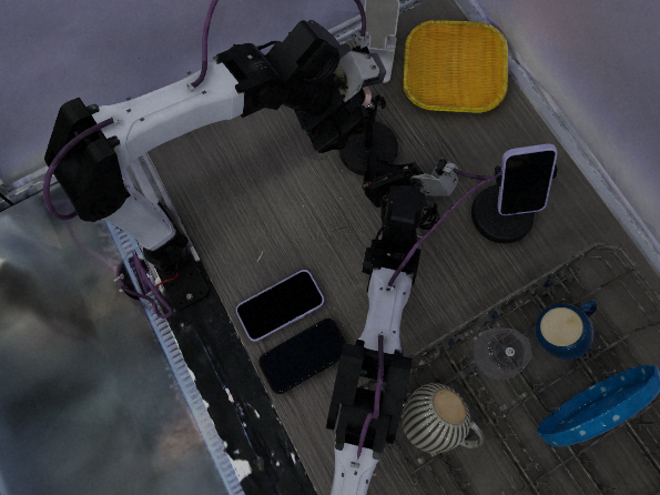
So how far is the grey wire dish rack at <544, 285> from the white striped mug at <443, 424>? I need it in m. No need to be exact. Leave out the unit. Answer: 0.28
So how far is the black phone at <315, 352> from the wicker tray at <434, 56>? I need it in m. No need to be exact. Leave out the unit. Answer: 0.63
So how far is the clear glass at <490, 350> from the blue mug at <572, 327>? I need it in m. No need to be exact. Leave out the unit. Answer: 0.13
